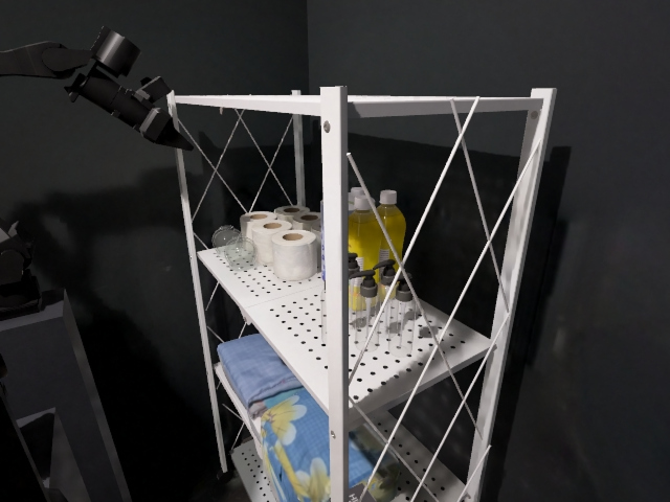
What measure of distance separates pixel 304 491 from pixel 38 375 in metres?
0.563

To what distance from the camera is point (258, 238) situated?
91.6 cm

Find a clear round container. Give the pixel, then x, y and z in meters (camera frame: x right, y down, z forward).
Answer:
(242,253), at (-0.217, 0.006, 0.889)

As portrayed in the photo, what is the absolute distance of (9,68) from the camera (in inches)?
24.33

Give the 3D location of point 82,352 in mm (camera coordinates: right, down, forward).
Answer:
(-574, 232, 863)

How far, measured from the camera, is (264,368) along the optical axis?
3.063 ft

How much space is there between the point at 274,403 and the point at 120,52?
0.793 meters

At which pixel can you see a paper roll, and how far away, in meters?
(296, 265), 0.846 meters

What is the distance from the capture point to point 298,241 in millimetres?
849

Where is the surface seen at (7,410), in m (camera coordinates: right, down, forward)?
(-0.188, 0.092, 0.218)

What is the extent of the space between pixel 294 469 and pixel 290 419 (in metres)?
0.093

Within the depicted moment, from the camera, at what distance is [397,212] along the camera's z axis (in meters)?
0.714

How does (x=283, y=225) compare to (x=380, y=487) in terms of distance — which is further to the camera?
(x=283, y=225)

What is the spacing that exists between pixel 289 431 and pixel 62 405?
0.476m

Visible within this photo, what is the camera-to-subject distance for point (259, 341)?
1.044 meters

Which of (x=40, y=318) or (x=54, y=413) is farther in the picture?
(x=40, y=318)

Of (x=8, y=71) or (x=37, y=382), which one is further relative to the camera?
(x=37, y=382)

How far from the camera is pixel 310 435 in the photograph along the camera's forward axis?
0.758 m

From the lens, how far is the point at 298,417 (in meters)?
0.786
